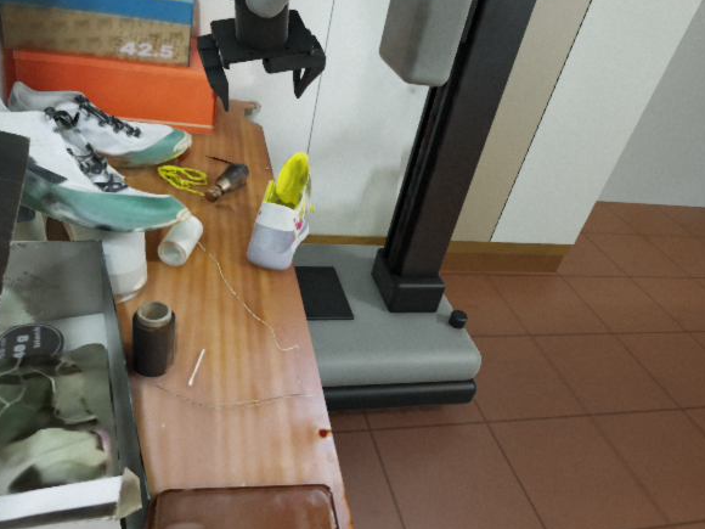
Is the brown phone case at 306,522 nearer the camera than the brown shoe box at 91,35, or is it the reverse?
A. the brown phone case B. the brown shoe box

A

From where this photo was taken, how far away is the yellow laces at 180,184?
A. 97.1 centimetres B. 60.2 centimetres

A

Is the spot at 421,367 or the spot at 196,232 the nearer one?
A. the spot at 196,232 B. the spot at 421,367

A

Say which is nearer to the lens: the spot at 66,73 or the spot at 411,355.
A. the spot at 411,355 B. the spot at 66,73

B

